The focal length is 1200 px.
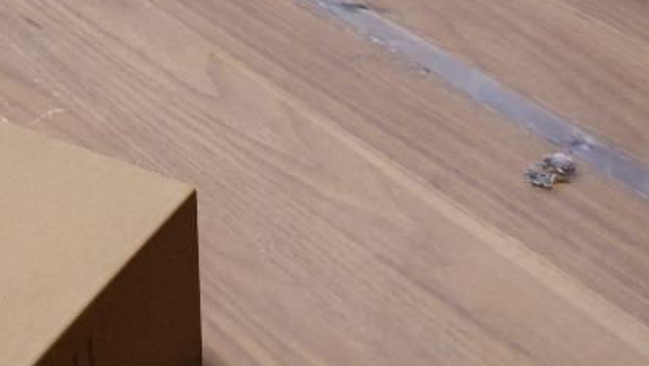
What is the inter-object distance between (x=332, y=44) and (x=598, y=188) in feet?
0.531

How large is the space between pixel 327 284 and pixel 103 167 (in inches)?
4.81

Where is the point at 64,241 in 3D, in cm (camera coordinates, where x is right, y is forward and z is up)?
(-8.0, 36.5, -1.8)

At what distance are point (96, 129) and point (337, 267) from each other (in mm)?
143

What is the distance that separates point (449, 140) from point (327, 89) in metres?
0.069

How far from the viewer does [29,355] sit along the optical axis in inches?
12.87

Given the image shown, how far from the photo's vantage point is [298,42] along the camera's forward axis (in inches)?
24.45

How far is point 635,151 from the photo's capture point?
0.557 metres

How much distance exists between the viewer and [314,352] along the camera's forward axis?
0.451 meters

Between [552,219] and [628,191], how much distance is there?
4.1cm

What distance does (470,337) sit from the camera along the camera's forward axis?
460mm

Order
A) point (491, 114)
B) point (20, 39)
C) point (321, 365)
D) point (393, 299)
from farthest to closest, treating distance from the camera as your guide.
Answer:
point (20, 39) → point (491, 114) → point (393, 299) → point (321, 365)

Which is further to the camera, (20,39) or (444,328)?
(20,39)

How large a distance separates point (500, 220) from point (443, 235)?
1.07 inches

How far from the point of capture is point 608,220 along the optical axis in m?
0.518

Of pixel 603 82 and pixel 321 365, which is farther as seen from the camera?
pixel 603 82

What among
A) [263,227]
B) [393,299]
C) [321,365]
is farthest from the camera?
[263,227]

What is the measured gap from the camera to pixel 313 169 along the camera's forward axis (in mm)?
538

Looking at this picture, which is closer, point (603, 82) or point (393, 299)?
point (393, 299)

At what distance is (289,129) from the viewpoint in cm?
56.2

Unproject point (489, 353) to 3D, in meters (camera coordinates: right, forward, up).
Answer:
(0.062, 0.454, -0.064)

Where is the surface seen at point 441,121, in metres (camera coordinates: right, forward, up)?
(0.055, 0.571, 0.029)

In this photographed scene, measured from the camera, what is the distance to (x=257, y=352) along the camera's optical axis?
1.476ft
